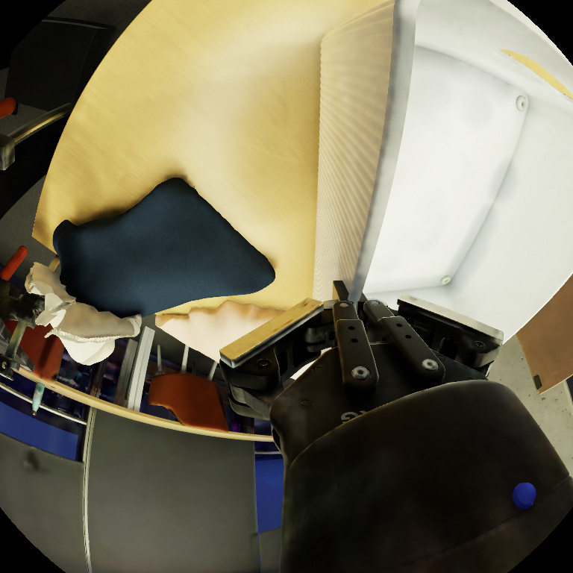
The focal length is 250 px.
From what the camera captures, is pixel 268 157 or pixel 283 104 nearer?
pixel 283 104

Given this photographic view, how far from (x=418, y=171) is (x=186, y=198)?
0.25m

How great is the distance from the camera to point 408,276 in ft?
1.22

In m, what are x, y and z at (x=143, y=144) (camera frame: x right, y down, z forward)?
(-0.148, -0.147, 0.200)

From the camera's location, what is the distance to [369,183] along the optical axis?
0.10m

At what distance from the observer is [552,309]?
0.26 meters

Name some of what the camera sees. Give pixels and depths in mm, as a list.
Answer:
- white cloth [77, 321]: 192 mm
- dark blue cloth [191, 258]: 263 mm
- chair [170, 392]: 1647 mm

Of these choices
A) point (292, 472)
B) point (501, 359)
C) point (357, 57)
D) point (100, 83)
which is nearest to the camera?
point (292, 472)

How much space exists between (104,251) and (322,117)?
25.9 cm

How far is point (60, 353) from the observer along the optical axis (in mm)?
1108

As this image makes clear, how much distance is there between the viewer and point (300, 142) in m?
0.22

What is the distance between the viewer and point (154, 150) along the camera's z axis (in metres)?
0.21

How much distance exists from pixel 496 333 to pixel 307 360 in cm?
9.6

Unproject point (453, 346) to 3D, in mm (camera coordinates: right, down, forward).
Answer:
(86, 31, 105)

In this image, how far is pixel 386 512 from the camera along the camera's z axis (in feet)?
0.08

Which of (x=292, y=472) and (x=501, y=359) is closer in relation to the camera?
(x=292, y=472)

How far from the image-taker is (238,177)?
0.25 m

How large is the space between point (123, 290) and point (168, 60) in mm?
241
